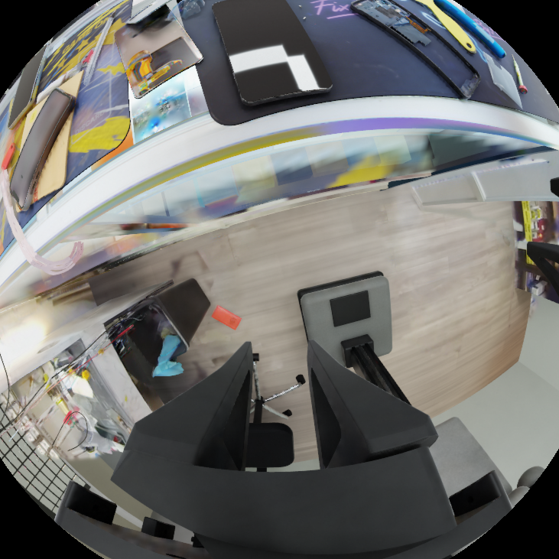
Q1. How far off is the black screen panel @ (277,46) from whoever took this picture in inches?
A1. Around 4.6in.

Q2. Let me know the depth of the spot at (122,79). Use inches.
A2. It's roughly 4.9in from the lens.

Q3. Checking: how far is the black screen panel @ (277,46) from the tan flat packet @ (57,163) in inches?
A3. approx 9.8in

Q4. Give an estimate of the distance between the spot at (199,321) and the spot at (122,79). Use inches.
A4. Approximately 40.5in.

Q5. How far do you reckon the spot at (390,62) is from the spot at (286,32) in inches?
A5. They're about 4.0in apart.

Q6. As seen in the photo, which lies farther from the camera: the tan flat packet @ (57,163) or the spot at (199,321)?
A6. The spot at (199,321).

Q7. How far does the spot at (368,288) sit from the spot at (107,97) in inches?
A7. roughly 45.0in

